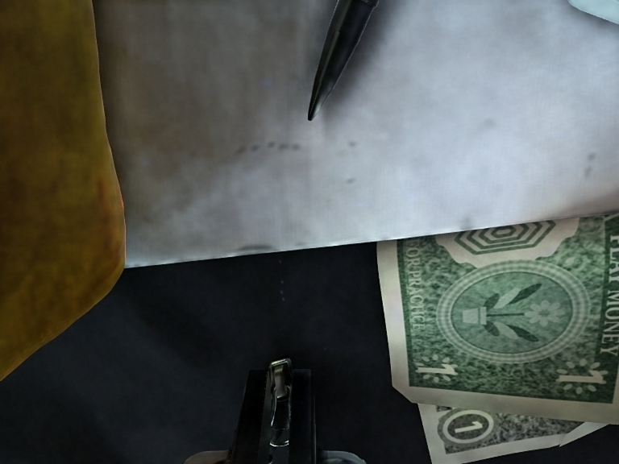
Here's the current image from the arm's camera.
Along the camera's viewing axis, the point at (430, 104) is 3.9 inches out.
The z-distance from the camera to the writing utensil seen at (335, 43) is 3.5 inches.
The distance separating the point at (59, 282) and the writing utensil seen at (335, 43) is roughly 2.6 inches.
The point at (312, 6) has a depth from the camera of 3.6 inches.
Measured point to point, the point at (361, 277) and the point at (312, 6) are 2.9 inches apart.
Comparing the point at (361, 277) and the point at (102, 182), the smaller distance from the camera belongs to the point at (102, 182).
Along the camera's viewing axis, the point at (442, 49) is 3.7 inches out.
In the real scene, the point at (102, 182) and the point at (442, 49) are separated by 2.9 inches, point to point.
